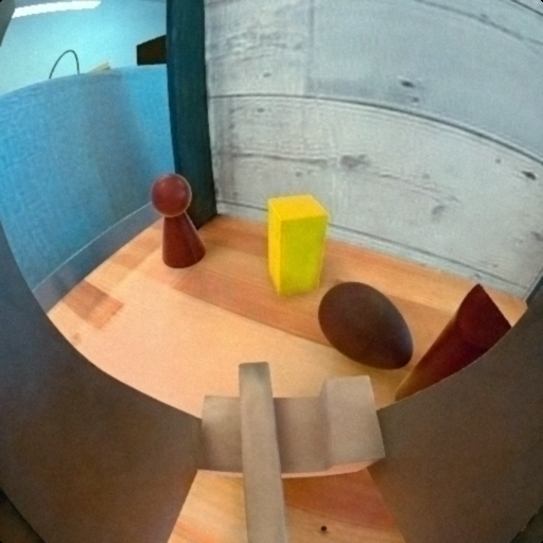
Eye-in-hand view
Q1. Of the yellow block at (292, 265) and the dark brown egg at (381, 346), which sits deeper in the scene?
A1. yellow block

Q2. the small wooden block at (349, 426) or pixel (316, 362) nearer to camera
A2. small wooden block at (349, 426)

Q3. What's the depth to the long wooden stick at (262, 526) in m?
A3. 0.045

Q4. Find the distance between pixel (348, 421) and the camera. Answer in m.
A4. 0.066

Q5. Distance of pixel (149, 379) from the lens in m?
A5. 0.129

Q6. Which is closer to where the photo was taken from, pixel (373, 475) or pixel (216, 224)?
A6. pixel (373, 475)

Q7. Is pixel (348, 316) less than 0.05 meters from the camera? Yes or no?
A7. no

Q8. Find the distance between pixel (262, 354) and the camera. Answer in m.
A8. 0.145

